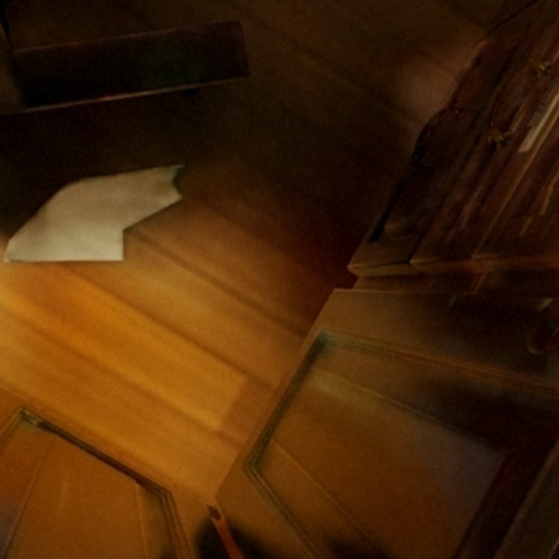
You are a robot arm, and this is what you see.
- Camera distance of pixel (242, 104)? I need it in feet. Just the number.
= 4.2
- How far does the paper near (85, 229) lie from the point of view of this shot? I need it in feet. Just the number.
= 4.1
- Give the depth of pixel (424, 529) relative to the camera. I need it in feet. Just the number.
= 2.0
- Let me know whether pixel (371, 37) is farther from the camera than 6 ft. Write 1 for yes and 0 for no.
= 0
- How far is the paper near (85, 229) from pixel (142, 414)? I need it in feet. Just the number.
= 0.8
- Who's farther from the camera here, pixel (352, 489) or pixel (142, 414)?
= pixel (142, 414)
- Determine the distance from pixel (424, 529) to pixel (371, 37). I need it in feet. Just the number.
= 2.8
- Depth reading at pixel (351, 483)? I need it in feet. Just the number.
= 2.5
